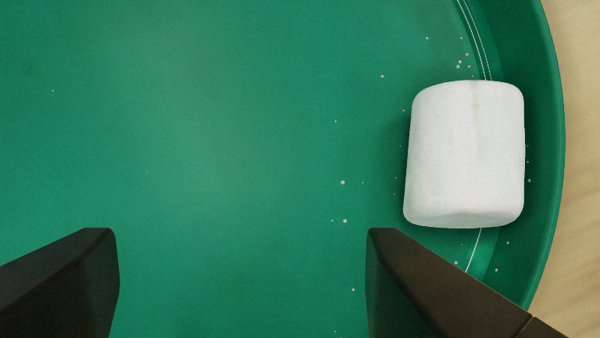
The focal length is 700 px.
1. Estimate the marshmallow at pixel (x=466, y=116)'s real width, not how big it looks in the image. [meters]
Somewhere near 0.025 meters.
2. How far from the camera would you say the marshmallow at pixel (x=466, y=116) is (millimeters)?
It's 151 millimeters away.
